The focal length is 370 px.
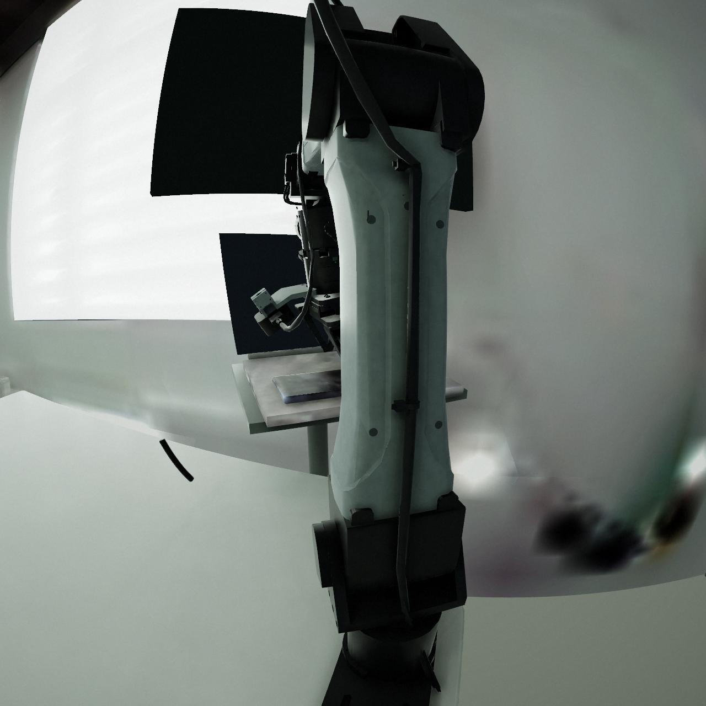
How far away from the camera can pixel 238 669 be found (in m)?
0.202

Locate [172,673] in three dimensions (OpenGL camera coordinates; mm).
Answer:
(-142, -251, -184)

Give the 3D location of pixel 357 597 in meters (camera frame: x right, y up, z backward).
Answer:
(0.003, -0.151, -0.193)

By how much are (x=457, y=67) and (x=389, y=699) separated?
384mm

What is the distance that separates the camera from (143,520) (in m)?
0.372

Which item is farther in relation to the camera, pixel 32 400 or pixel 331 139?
pixel 32 400

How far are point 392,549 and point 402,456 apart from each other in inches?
2.12

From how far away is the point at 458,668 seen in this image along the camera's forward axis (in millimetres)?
204

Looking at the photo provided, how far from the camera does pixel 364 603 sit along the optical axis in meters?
0.187

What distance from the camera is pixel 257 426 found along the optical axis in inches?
16.42

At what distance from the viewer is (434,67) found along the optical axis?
14.4cm

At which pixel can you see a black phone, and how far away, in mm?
(293, 388), 459 mm

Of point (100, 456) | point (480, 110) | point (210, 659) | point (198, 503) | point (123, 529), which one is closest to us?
point (480, 110)

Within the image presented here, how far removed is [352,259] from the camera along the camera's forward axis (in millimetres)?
167

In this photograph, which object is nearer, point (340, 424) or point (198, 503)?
point (340, 424)

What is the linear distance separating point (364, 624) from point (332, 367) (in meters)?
0.419

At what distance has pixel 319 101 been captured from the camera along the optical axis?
144 mm

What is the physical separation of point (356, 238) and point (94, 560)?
0.420m
